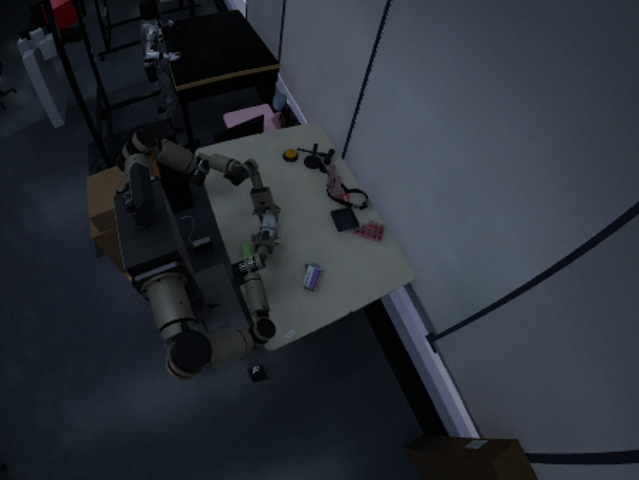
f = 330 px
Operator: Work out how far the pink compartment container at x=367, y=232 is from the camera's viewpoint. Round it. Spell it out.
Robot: Five feet
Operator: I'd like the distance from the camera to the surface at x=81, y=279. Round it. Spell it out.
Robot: Seven feet
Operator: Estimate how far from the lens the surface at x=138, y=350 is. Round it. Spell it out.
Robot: Six feet
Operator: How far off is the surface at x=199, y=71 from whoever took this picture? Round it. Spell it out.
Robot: Seven feet
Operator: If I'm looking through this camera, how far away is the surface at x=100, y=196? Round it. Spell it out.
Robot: Four feet
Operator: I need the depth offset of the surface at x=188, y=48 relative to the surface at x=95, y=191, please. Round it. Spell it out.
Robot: Three feet
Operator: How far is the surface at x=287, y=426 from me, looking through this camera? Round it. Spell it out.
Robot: Six feet
